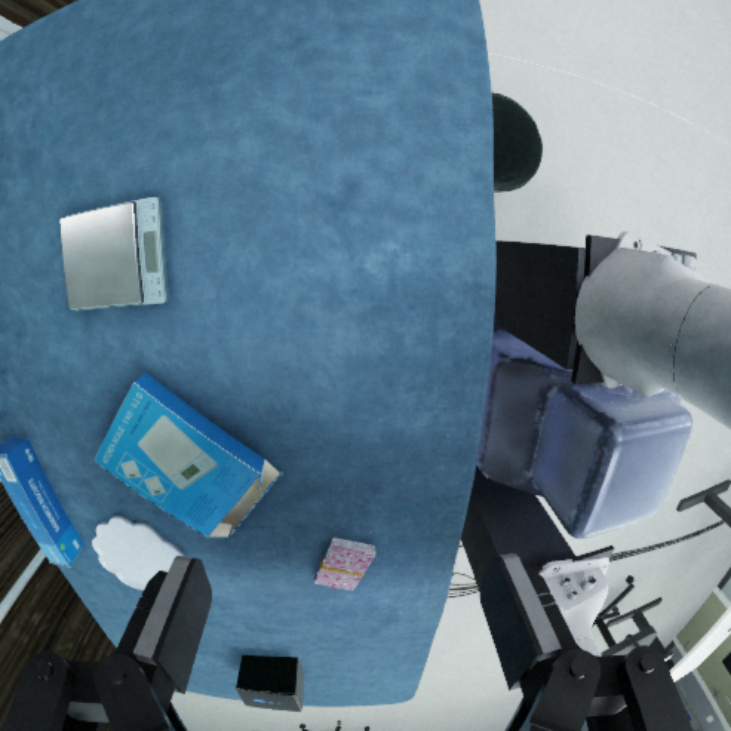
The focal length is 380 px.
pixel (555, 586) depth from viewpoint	48.7 cm.
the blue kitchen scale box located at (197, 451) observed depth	36.3 cm.
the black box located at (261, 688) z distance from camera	49.1 cm.
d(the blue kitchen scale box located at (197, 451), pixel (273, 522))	14.6 cm.
